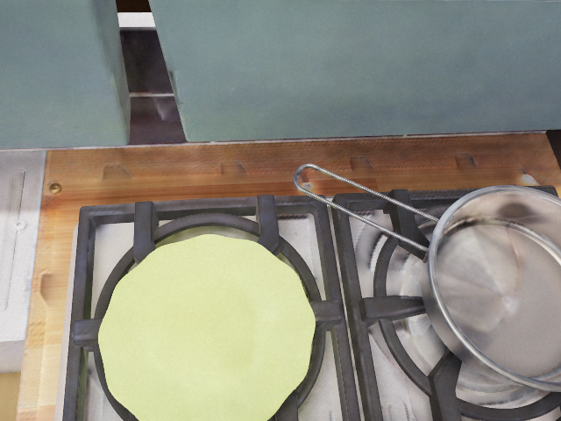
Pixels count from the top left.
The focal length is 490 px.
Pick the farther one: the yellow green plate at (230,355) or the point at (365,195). The point at (365,195).
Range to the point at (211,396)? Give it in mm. About 215 mm.
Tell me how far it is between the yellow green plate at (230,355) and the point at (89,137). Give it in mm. About 125 mm.
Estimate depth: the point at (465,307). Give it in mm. About 247 mm.
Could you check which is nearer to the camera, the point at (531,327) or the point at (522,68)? The point at (522,68).
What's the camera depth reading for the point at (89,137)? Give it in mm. About 240 mm.
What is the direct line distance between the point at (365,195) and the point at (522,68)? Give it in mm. About 104 mm.
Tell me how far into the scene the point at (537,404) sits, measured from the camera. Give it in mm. About 237 mm.
